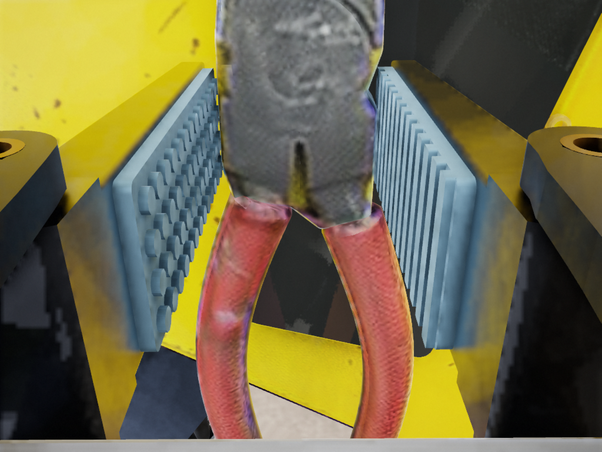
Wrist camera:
More than 5 centimeters between the camera and the red handled pliers near x=292, y=139? (Y/N) -> Y
What distance separates the red handled pliers near x=292, y=139 from the point at x=311, y=283? Tell me briefly. -> 7.8 centimeters or so.
Give the 3D distance separating the point at x=355, y=3 and the point at x=409, y=102. Tell me briefly. -> Around 2.7 centimeters.
